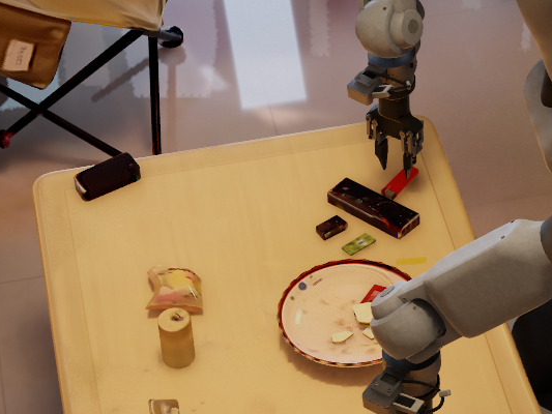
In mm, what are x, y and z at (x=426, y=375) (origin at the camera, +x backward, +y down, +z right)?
(-2774, 213, 190)

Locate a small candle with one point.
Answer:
[172, 332]

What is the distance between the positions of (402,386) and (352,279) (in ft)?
2.12

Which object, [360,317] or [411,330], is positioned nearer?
[411,330]

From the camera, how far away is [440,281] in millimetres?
2661

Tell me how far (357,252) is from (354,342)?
214 mm

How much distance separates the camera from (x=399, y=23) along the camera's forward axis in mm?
3305

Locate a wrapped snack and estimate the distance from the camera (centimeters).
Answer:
(179, 288), 338.2 centimeters

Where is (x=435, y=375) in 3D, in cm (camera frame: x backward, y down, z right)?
(-278.8, 21.4, 20.3)

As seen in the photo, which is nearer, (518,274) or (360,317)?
(518,274)

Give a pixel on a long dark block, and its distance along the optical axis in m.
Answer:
(361,206), 3.525 m

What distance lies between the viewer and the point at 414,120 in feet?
11.35

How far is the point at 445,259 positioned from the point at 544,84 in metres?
0.51

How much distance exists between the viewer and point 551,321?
343.0cm

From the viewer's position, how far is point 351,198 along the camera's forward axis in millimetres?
3541

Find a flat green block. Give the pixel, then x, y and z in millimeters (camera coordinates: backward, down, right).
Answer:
[352, 249], at (-3475, 68, 121)

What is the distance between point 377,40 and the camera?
331.8cm

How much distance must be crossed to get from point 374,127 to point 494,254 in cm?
90.9

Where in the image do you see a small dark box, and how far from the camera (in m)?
[328,229], 3.502 m

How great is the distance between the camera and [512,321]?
140.36 inches

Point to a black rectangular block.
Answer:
[113, 173]

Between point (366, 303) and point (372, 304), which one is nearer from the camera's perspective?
point (372, 304)

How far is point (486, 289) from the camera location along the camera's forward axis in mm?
2635
